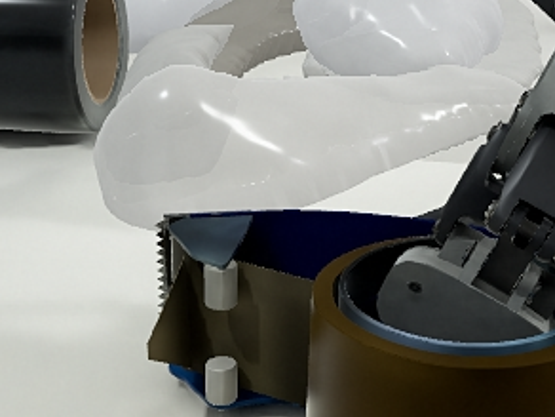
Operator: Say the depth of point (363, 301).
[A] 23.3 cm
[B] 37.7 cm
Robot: B
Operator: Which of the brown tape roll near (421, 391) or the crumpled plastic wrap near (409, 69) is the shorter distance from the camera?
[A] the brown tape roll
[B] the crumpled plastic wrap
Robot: A
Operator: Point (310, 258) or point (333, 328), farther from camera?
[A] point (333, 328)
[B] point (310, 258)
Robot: B
